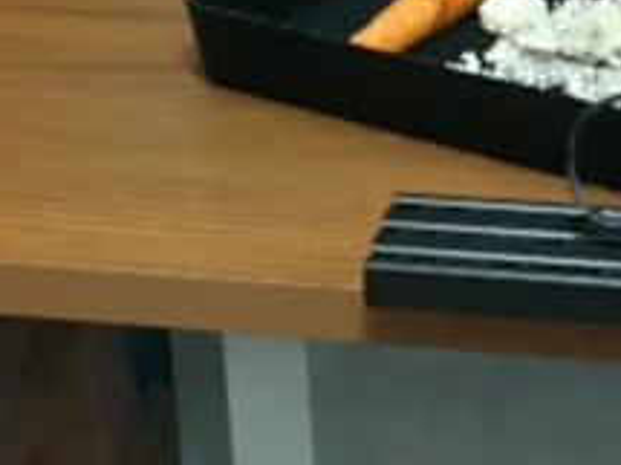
Let me know the depth of pixel 350,151. Use centimetres. Just the number.
101

Estimate depth: pixel 521,446. Use centimetres. Just the number.
189

Which object has the greater depth, pixel 96,371 or pixel 339,119?
pixel 96,371

depth from camera for pixel 587,388
Use centimetres. Just the number.
185

Need depth of pixel 272,157 from the camera. Use centimetres. Just the number.
101

